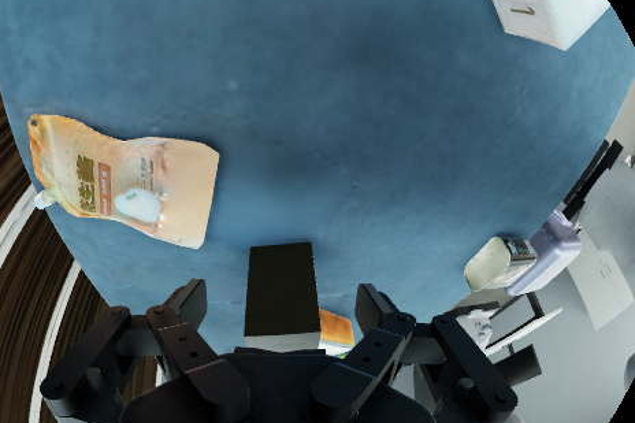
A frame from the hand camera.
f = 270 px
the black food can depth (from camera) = 307 mm
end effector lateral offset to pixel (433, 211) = right by 160 mm
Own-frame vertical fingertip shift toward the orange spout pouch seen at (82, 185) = up
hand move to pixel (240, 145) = left by 31 mm, up by 89 mm, forward by 54 mm
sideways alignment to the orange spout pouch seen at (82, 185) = left by 161 mm
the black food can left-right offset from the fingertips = right by 303 mm
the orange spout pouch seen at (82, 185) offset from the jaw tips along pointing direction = 33 mm
